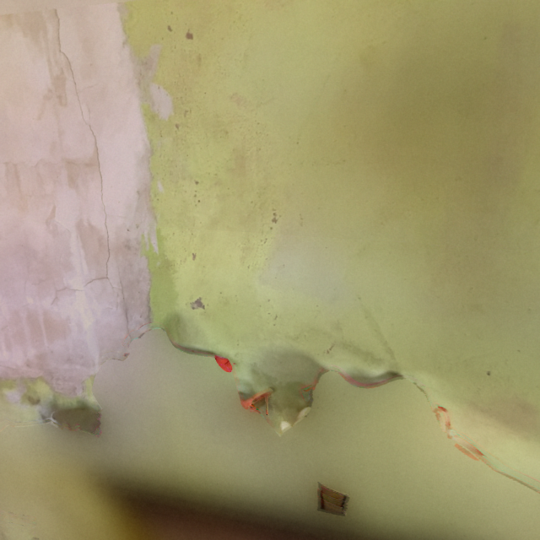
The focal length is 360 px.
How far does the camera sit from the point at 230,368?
450 millimetres

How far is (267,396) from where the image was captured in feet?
1.457

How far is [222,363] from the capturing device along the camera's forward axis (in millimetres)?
450
